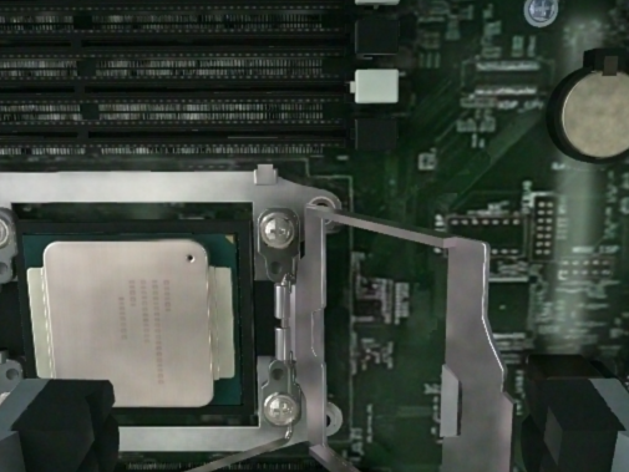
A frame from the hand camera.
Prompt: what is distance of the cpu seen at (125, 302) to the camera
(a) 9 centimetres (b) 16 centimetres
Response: b

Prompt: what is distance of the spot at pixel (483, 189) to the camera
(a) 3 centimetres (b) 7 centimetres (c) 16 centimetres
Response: c

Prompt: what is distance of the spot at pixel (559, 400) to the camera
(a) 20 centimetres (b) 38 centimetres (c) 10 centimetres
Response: c

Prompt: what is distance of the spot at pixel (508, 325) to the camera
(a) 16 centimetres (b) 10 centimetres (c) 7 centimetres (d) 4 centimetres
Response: a

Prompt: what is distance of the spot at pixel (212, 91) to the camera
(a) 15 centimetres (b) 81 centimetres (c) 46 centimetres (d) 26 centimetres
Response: a

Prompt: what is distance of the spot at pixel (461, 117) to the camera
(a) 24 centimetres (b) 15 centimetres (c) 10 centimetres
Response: b

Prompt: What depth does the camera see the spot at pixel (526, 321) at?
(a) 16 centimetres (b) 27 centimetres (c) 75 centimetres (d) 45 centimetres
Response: a

